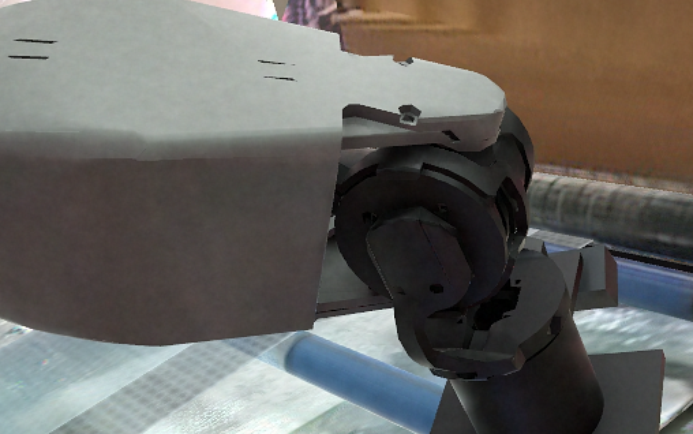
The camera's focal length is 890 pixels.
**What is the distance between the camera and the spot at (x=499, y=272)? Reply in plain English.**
I'd estimate 301 millimeters.

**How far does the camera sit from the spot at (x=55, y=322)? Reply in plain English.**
It's 303 millimeters away.

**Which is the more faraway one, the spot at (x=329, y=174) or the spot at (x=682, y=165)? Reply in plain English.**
The spot at (x=682, y=165) sits farther back.

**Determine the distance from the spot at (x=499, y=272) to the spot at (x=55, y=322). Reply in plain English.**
~149 millimeters

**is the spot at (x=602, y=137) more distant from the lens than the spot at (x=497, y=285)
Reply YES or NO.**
YES

